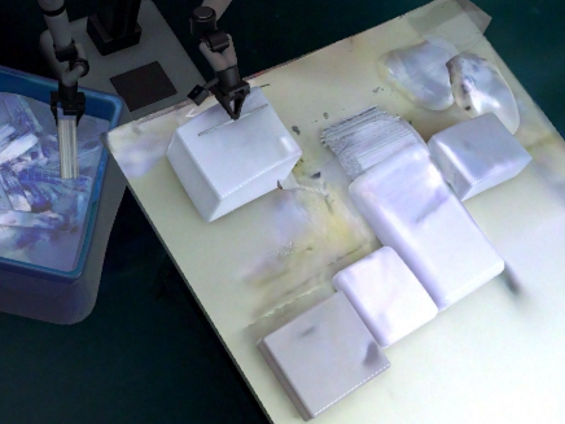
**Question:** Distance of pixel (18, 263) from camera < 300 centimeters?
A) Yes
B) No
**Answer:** A

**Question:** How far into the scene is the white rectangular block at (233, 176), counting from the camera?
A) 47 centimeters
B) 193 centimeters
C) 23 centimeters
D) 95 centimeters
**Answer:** B

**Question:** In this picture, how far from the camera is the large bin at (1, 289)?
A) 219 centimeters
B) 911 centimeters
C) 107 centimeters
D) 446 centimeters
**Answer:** A

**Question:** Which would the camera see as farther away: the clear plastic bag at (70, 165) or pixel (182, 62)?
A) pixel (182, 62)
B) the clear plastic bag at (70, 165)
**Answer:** A

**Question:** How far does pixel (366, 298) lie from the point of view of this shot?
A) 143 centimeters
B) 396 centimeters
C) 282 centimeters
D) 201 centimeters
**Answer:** D

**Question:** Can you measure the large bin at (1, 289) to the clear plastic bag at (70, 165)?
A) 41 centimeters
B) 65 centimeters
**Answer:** A

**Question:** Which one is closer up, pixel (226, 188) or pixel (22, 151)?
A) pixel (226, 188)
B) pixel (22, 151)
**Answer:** A

